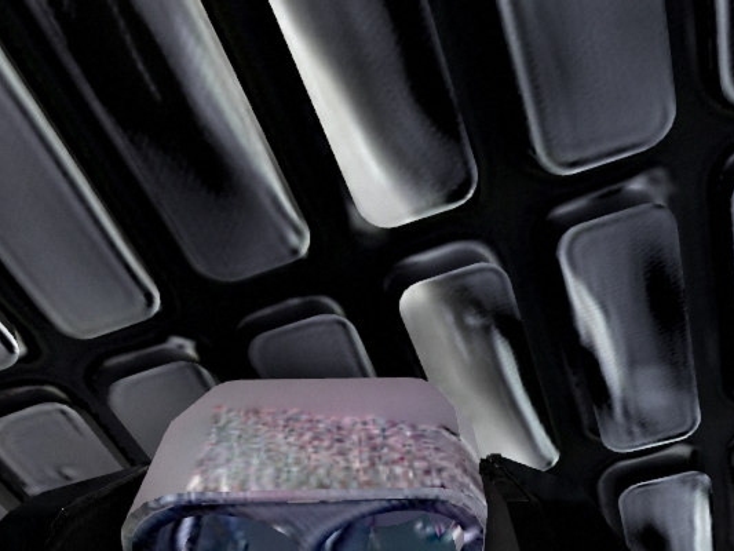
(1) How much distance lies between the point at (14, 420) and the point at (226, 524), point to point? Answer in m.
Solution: Somewhere around 0.058 meters.
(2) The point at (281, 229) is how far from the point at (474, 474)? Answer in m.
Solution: Just about 0.052 meters.
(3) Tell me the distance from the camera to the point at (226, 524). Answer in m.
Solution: 0.098 meters from the camera.
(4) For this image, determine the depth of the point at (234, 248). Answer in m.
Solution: Close to 0.107 meters.
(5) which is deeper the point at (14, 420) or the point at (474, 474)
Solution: I'd go with the point at (14, 420).
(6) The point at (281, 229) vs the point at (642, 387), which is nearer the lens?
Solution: The point at (281, 229), it seems.
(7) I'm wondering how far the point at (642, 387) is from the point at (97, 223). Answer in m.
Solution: Around 0.113 meters.
